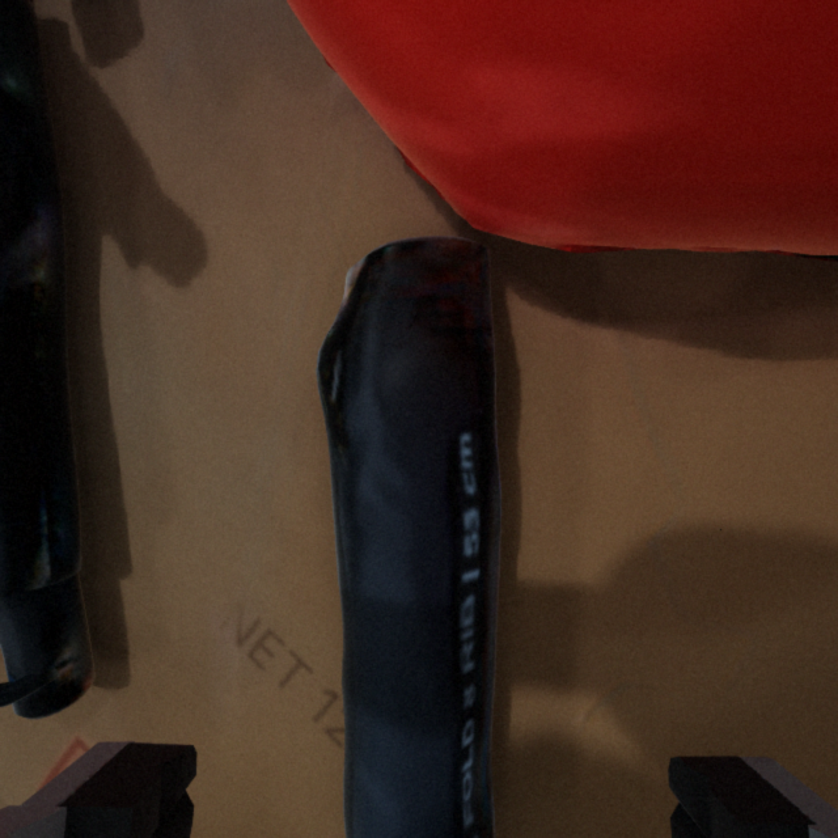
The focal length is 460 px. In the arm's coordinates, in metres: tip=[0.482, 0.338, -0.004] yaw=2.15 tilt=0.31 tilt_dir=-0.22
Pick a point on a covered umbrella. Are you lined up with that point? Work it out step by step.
Covered umbrella: pixel (426, 617)
Where the gripper would land: (479, 593)
Offset right in the image ≈ -0.015 m
Offset up in the image ≈ -0.005 m
Image right, in the arm's axes = (cos(yaw), sin(yaw)) = (cos(2.15), sin(2.15)) = (-0.547, 0.837)
Image up, in the arm's axes = (-sin(yaw), cos(yaw)) = (-0.837, -0.547)
Move = offset right × image right + offset up × image up = -0.015 × (-0.547, 0.837) + (-0.005) × (-0.837, -0.547) = (0.012, -0.010) m
Target = tip + move = (0.482, 0.338) + (0.012, -0.010) = (0.494, 0.328) m
Length of the move = √(0.012² + (-0.010)²) = 0.016 m
Lined up (within 0.02 m)? 0.016 < 0.02, so yes
